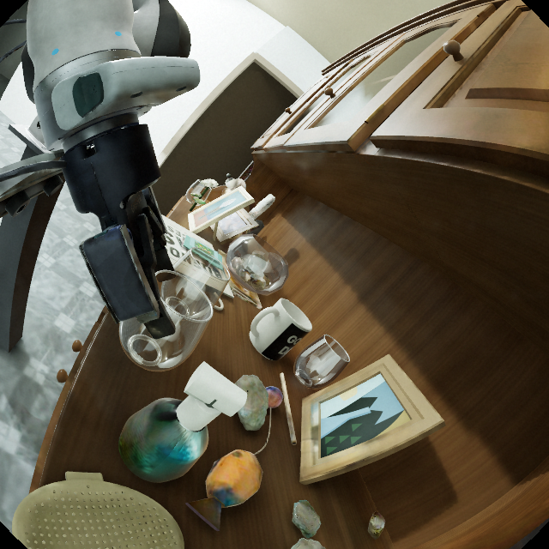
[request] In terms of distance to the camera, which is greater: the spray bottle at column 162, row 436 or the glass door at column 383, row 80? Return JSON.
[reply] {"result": "glass door"}
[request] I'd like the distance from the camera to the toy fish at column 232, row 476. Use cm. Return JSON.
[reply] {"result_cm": 16.2}
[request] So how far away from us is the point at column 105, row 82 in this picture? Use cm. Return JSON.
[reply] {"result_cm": 7.5}
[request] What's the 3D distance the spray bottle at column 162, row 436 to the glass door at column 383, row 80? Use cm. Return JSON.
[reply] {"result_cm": 60.3}
